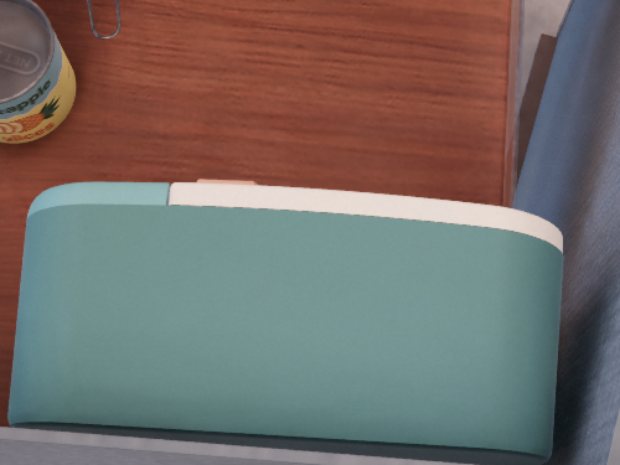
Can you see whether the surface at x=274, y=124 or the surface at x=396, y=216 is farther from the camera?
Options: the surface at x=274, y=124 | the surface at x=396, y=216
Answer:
the surface at x=274, y=124
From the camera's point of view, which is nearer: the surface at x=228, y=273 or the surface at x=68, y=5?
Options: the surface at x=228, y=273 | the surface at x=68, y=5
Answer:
the surface at x=228, y=273
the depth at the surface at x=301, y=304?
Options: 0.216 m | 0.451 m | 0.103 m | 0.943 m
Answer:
0.451 m
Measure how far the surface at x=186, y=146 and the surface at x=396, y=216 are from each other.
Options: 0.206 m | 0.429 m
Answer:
0.206 m
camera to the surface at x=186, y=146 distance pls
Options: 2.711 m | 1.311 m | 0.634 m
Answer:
0.634 m
